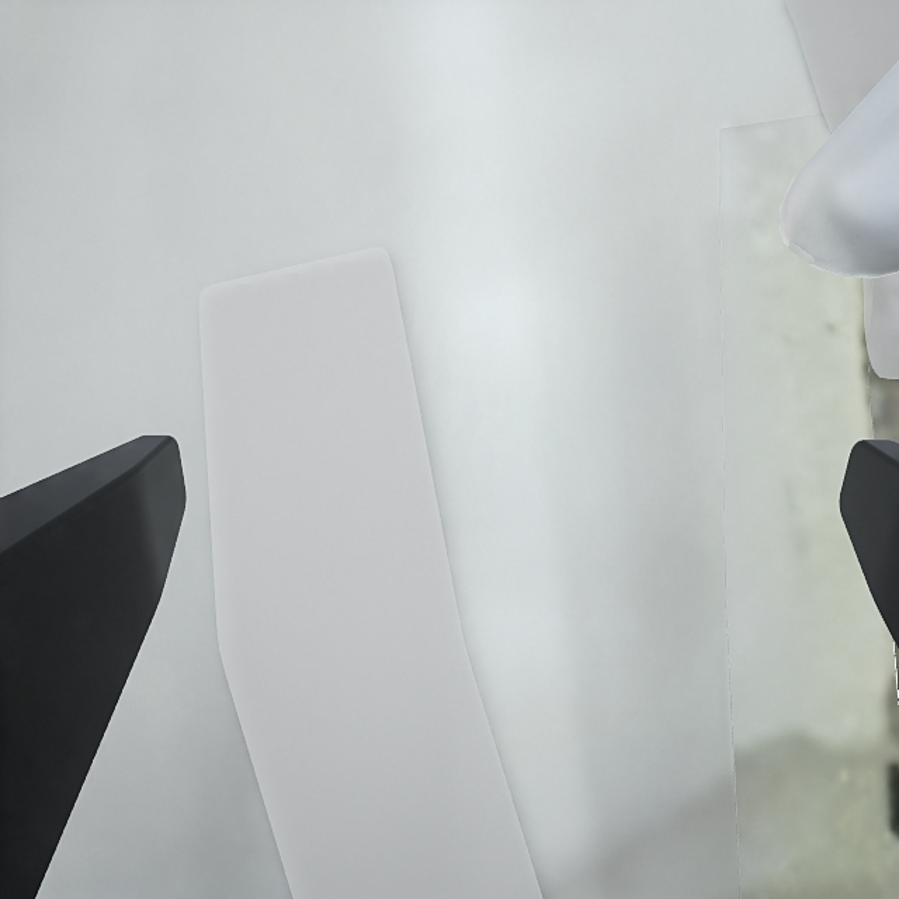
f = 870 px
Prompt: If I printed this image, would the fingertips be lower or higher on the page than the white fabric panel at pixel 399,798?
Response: higher

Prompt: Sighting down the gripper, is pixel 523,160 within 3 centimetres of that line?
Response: yes

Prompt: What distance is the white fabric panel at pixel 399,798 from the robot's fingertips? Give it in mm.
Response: about 174 millimetres

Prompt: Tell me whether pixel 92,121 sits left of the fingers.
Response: yes

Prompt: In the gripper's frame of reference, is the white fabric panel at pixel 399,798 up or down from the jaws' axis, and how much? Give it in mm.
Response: 153 millimetres down

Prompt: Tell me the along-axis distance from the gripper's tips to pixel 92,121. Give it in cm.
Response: about 21.4 centimetres

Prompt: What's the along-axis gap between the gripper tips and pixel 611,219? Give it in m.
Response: about 0.195 metres

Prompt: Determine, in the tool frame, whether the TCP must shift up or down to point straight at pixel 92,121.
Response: up

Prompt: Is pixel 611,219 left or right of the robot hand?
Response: right

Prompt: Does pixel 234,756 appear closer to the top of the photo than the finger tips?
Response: no

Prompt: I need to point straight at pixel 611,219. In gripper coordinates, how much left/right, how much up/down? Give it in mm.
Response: 45 millimetres right; 11 millimetres down

